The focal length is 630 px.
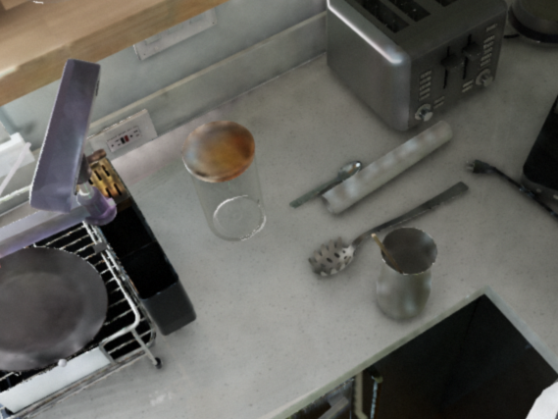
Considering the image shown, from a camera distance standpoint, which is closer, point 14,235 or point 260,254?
point 14,235

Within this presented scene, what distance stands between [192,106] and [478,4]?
23.01 inches

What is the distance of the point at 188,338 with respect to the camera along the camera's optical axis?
105.1cm

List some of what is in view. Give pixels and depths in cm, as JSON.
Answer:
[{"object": "dark plate", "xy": [55, 300], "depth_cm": 96.0}, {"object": "glass jar", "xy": [239, 216], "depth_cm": 108.1}, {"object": "metal pitcher", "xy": [408, 288], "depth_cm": 94.8}]

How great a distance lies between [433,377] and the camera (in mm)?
1394

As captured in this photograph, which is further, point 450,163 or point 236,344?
point 450,163

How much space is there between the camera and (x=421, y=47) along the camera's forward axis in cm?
110.7

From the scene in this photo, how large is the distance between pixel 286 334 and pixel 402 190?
353 mm

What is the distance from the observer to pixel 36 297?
0.965 m

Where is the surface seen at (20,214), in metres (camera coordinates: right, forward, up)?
(-0.515, 1.233, -0.010)

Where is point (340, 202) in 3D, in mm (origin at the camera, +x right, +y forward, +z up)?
(112, 1138, 12)

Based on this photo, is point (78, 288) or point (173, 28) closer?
point (78, 288)

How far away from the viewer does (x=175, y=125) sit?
1.315 metres

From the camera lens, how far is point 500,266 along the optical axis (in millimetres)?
1071

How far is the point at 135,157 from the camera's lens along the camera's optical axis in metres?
1.287

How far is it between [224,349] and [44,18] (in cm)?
58.1

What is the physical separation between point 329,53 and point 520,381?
74.2 centimetres

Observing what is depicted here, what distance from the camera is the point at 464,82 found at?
1.234 meters
